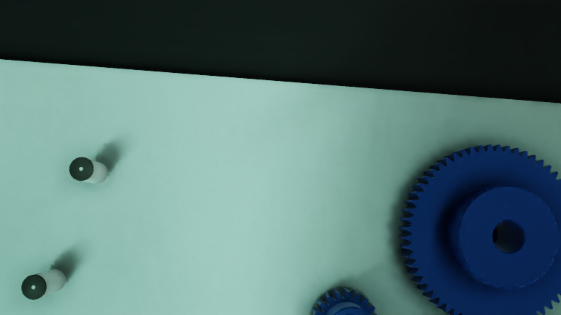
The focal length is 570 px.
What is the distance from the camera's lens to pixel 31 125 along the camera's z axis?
7.99 inches

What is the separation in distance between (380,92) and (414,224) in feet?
0.163

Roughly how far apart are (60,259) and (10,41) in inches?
3.28

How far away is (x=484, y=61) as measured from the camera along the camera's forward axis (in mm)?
221

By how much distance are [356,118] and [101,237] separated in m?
0.099

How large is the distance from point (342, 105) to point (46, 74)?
0.350 feet

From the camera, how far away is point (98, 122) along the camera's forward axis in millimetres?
204

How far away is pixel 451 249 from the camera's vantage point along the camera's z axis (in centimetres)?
19.3

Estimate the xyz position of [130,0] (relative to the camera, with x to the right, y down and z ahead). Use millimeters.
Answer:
(-57, -59, 217)

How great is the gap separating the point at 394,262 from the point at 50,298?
120 millimetres

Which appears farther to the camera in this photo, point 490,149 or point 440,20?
point 440,20

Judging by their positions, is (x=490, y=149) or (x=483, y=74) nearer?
(x=490, y=149)

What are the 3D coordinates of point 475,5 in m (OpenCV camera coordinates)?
(0.076, -0.059, 0.223)

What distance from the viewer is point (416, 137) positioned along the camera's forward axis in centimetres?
20.9

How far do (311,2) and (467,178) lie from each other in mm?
88

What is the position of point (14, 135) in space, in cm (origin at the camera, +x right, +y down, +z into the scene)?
(-9.4, -0.8, 20.2)

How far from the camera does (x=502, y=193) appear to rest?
18.7cm

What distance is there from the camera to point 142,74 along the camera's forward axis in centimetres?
20.6

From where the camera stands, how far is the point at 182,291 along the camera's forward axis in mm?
200

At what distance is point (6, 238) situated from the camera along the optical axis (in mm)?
199
